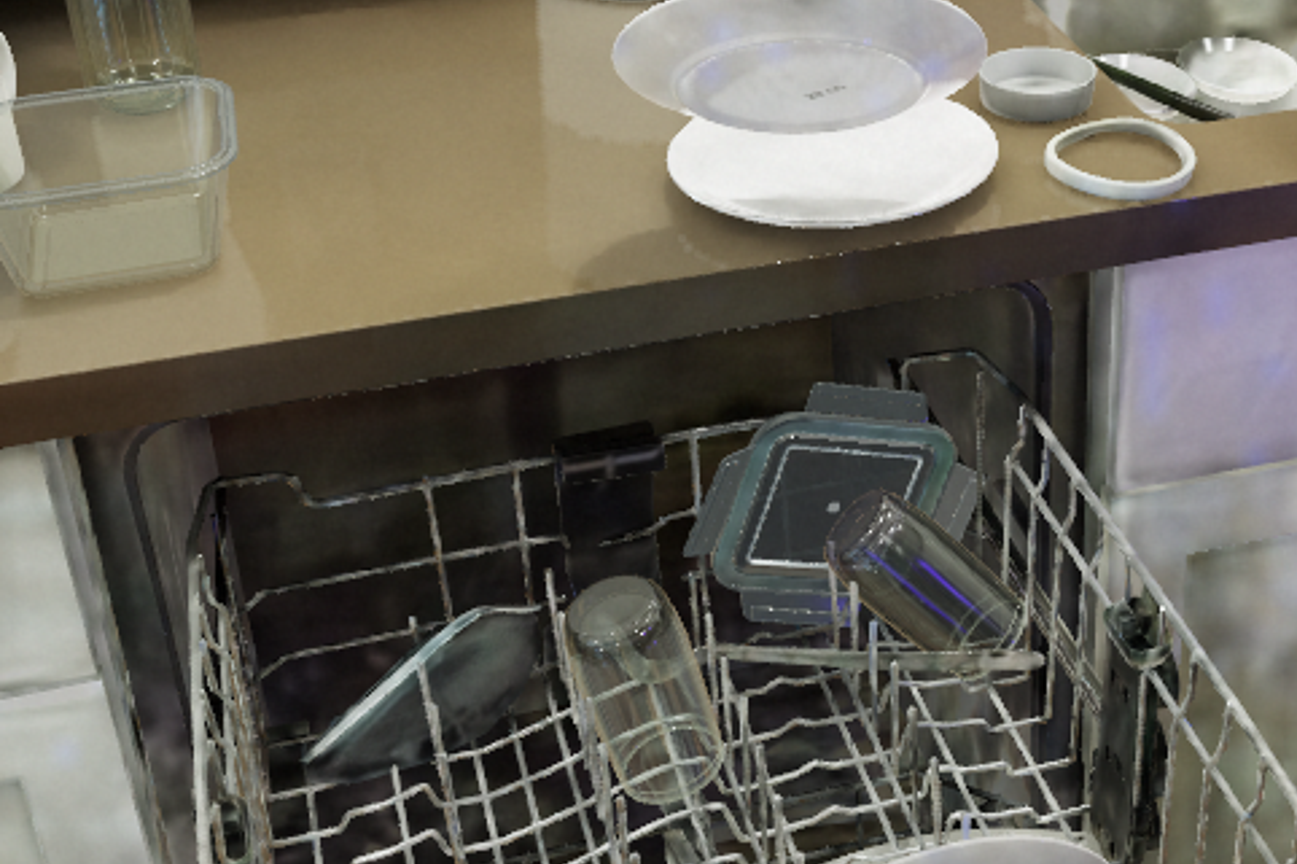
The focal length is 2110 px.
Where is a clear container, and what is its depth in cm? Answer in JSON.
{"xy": [146, 165], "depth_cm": 127.4}
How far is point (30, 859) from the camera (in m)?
1.264
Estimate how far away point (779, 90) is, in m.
1.136
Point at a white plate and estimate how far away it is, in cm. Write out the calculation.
Location: (762, 65)
Opposite edges: (613, 55), (987, 55)
Apparent size = 987 - 613 = 374 px
Actual size ~ 19.8 cm
Depth = focal length * actual size / apparent size = 2110 * 19.8 / 374 = 111.7 cm
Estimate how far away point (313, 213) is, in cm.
126.7
